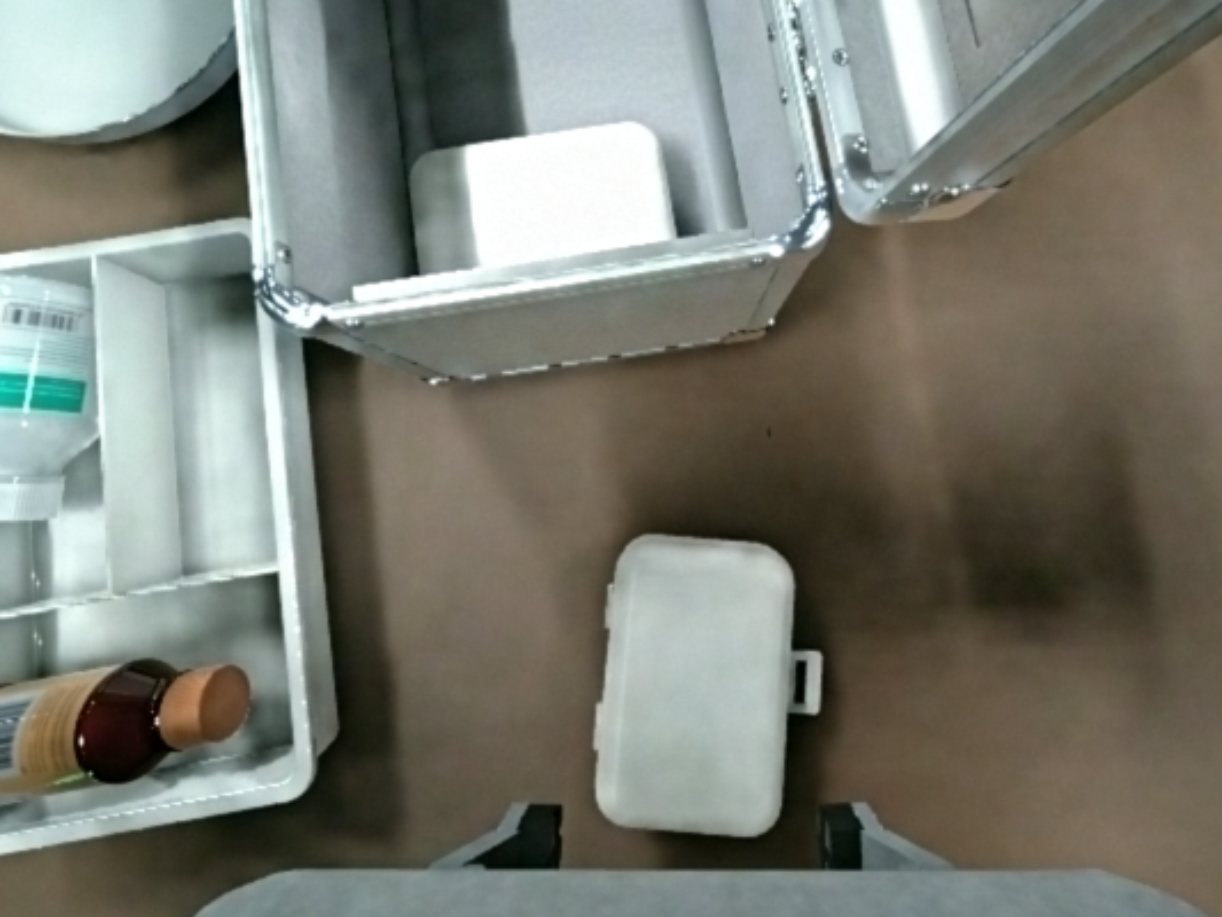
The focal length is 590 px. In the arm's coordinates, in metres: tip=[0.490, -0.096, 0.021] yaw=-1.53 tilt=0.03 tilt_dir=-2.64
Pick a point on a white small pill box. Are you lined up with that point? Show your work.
White small pill box: pixel (688, 743)
Where the gripper would land: (686, 751)
Offset right in the picture ≈ 0.001 m
Offset up in the picture ≈ 0.003 m
Picture right, in the arm's axes = (cos(yaw), sin(yaw)) = (cos(-1.53), sin(-1.53)) = (0.041, -0.999)
Picture up, in the arm's axes = (-sin(yaw), cos(yaw)) = (0.999, 0.041)
Move = offset right × picture right + offset up × picture up = 0.001 × (0.041, -0.999) + 0.003 × (0.999, 0.041) = (0.003, -0.001) m
New position = tip + move = (0.490, -0.096) + (0.003, -0.001) = (0.493, -0.097) m
Length of the move = √(0.003² + (-0.001)²) = 0.003 m
Lined up (within 0.02 m)? 0.003 < 0.02, so yes
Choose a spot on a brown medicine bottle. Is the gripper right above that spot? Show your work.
Brown medicine bottle: pixel (111, 743)
Where the gripper would land: (686, 751)
Offset right in the picture ≈ -0.211 m
Offset up in the picture ≈ 0.007 m
Picture right, in the arm's axes = (cos(yaw), sin(yaw)) = (cos(-1.53), sin(-1.53)) = (0.041, -0.999)
Picture up, in the arm's axes = (-sin(yaw), cos(yaw)) = (0.999, 0.041)
Move = offset right × picture right + offset up × picture up = -0.211 × (0.041, -0.999) + 0.007 × (0.999, 0.041) = (-0.002, 0.211) m
New position = tip + move = (0.490, -0.096) + (-0.002, 0.211) = (0.488, 0.115) m
Length of the move = √((-0.002)² + 0.211²) = 0.211 m
Lined up (within 0.02 m)? 0.211 ≥ 0.02, so no
